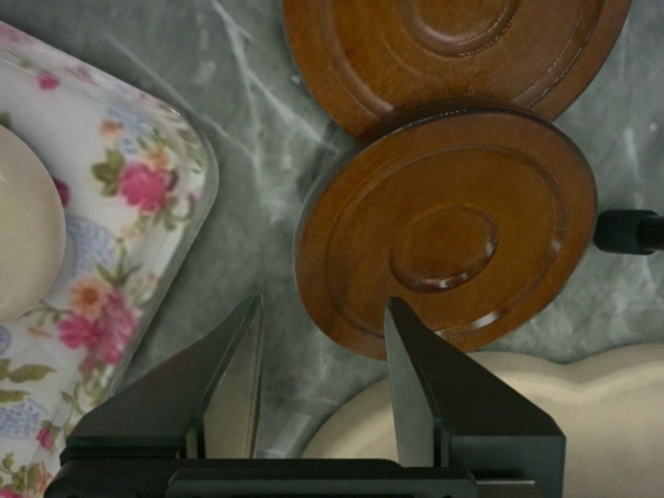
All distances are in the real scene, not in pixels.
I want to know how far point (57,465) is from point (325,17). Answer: About 19.6cm
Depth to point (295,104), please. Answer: About 20.3cm
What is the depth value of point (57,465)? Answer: About 23.9cm
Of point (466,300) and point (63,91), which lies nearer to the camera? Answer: Point (63,91)
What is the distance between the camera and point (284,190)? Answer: About 21.7cm
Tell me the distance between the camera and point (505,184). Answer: About 20.9cm
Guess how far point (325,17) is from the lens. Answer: About 18.0cm
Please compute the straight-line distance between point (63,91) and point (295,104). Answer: About 7.2cm
